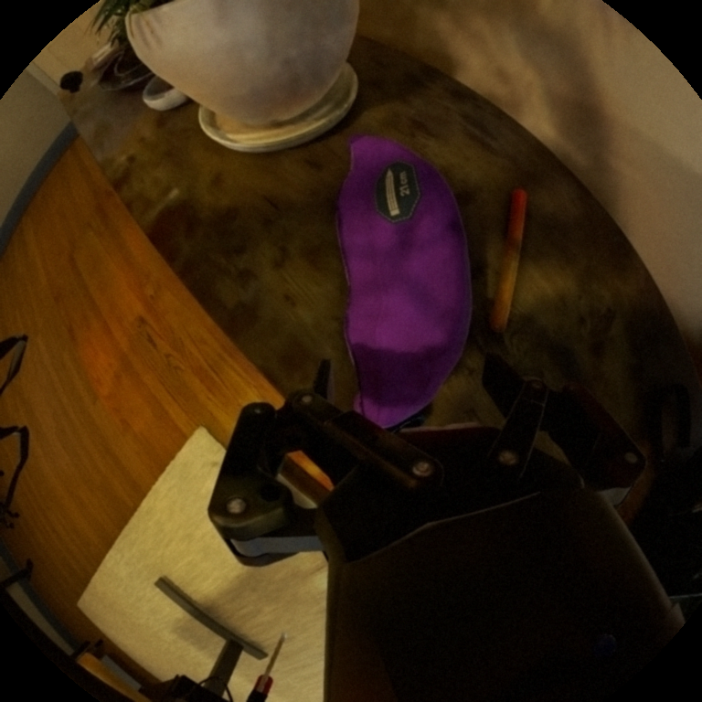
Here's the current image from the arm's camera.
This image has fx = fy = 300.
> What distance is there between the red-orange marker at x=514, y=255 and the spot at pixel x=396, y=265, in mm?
I get 108 millimeters.
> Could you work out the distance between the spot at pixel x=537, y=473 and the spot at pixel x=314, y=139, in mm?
They're about 282 millimeters apart.
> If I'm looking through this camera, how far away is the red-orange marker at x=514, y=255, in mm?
195 millimeters from the camera.
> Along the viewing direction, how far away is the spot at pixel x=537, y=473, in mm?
The camera is 71 millimeters from the spot at pixel x=537, y=473.
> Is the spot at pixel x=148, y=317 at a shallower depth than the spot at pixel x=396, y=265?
No
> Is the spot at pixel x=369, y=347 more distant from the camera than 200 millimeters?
No
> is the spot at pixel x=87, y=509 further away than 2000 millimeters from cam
No
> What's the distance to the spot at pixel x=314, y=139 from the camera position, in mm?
The camera is 217 millimeters from the spot at pixel x=314, y=139.
